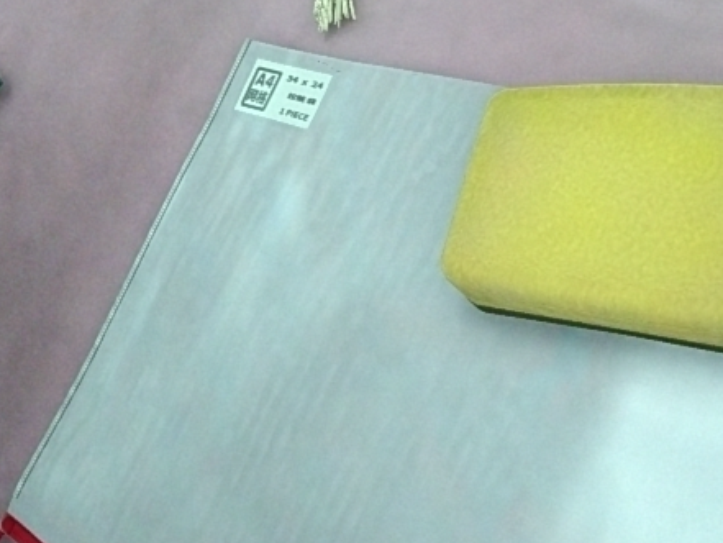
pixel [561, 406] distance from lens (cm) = 20.8
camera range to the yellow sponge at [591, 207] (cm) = 19.1
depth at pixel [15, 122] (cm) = 42.9
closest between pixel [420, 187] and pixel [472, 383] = pixel [472, 383]
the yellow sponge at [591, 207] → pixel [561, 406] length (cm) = 6.3
